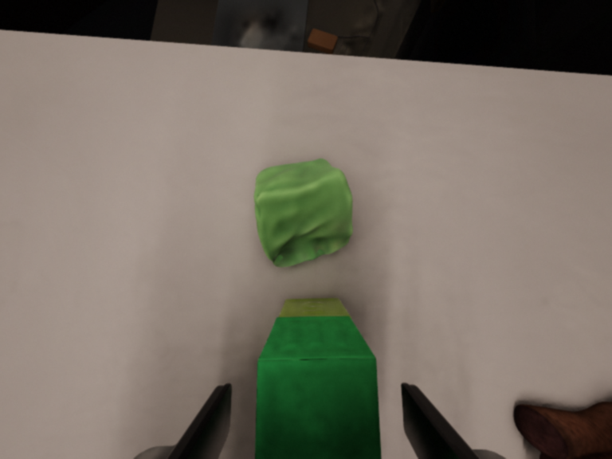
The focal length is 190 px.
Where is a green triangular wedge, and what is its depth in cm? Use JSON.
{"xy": [287, 218], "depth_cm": 16.0}
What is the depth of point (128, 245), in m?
0.198
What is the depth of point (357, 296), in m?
0.193
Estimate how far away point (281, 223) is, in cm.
16.3
